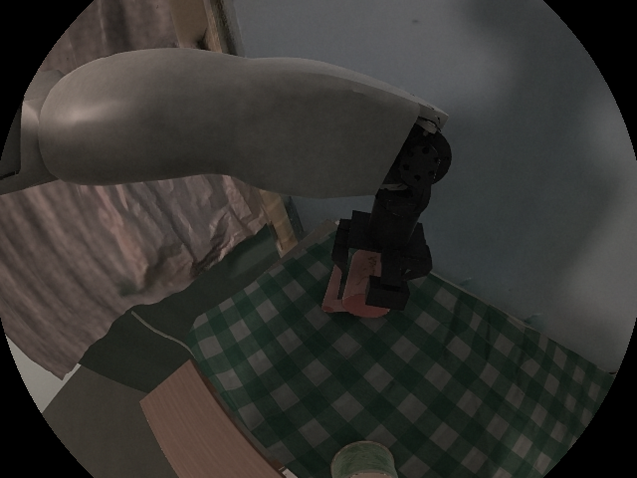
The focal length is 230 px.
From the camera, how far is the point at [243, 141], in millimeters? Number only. 120
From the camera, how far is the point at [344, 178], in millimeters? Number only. 159
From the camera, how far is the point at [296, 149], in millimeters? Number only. 129
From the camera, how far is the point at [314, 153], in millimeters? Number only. 134
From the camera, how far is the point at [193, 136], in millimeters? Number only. 105
